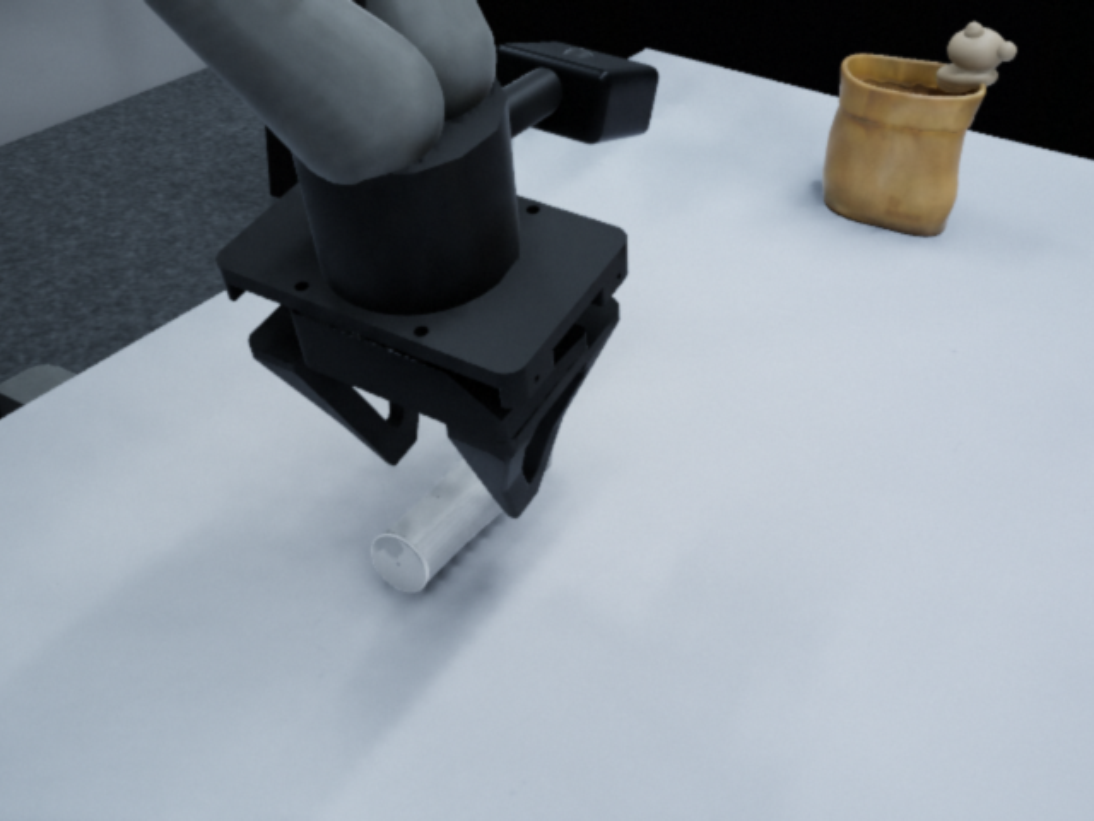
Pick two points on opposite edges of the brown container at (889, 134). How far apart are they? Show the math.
Real span ≈ 7.0 cm
Edge pixels: (839, 91), (963, 142)
Span in the image = √((963 - 839)² + (142 - 91)²) = 134 px
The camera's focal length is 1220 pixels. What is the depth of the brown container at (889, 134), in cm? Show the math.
Distance from the camera = focal length · real span / span in the image = 1220 · 7.0 / 134 = 63.7 cm
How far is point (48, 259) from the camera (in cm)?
185.4
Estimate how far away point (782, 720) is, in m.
0.370
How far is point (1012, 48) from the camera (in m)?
0.631
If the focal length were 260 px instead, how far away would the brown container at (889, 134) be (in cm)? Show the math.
Distance from the camera = focal length · real span / span in the image = 260 · 7.0 / 134 = 13.6 cm
